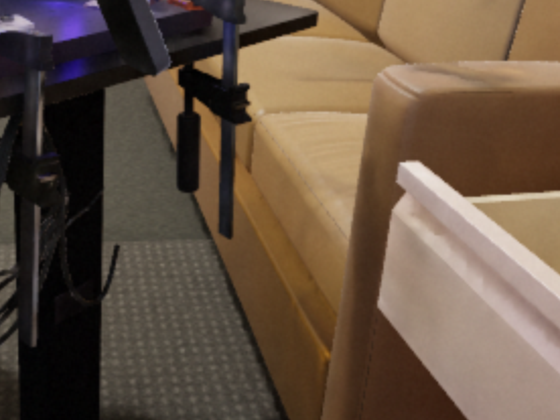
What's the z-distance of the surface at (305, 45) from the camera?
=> around 6.5 feet
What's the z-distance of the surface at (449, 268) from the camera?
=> around 2.3 feet
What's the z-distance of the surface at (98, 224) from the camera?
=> around 2.8 feet
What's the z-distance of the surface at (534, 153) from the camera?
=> around 3.1 feet
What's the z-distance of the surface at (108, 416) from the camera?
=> around 4.6 feet
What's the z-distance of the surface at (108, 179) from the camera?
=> around 7.2 feet
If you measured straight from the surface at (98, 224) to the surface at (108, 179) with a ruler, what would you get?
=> around 4.5 feet
